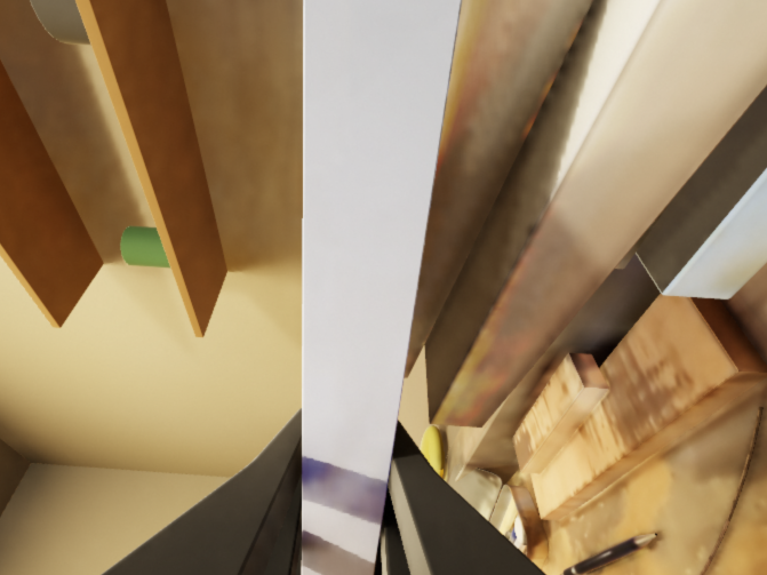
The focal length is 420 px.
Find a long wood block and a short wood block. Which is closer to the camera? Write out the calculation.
Long wood block: pixel (653, 365), depth: about 25.6 cm
Short wood block: pixel (583, 375), depth: about 30.4 cm
Compare the depths: 25.6 < 30.4
Closer: long wood block
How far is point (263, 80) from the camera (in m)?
0.881
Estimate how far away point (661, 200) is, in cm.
6.5
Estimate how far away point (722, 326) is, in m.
0.218
